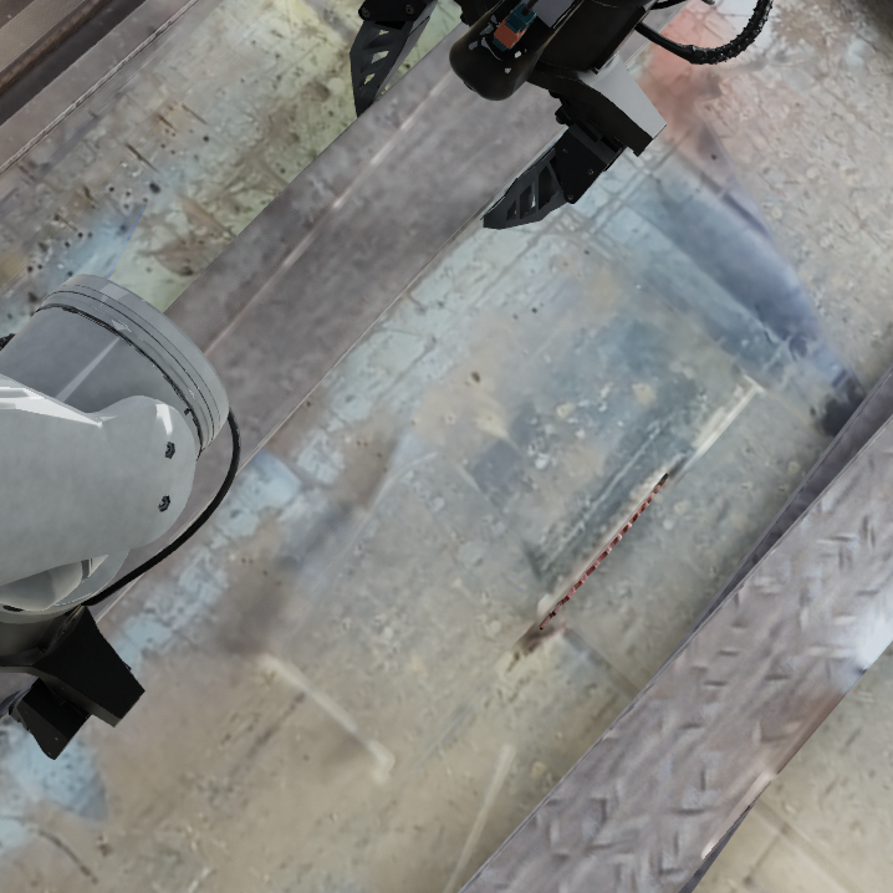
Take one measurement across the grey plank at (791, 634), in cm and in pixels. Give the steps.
Real size ≈ 7.1 cm
Endpoints: (737, 585), (851, 688)
Apparent size = √((851 - 737)² + (688 - 585)²) = 154 px
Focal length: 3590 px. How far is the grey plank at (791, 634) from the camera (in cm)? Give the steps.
Depth = focal length × real size / apparent size = 3590 × 7.1 / 154 = 165.5 cm
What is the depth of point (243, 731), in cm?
156.7
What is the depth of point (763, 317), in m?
1.794
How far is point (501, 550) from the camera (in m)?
1.665
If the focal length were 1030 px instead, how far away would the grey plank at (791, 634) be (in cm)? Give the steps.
Depth = focal length × real size / apparent size = 1030 × 7.1 / 154 = 47.5 cm
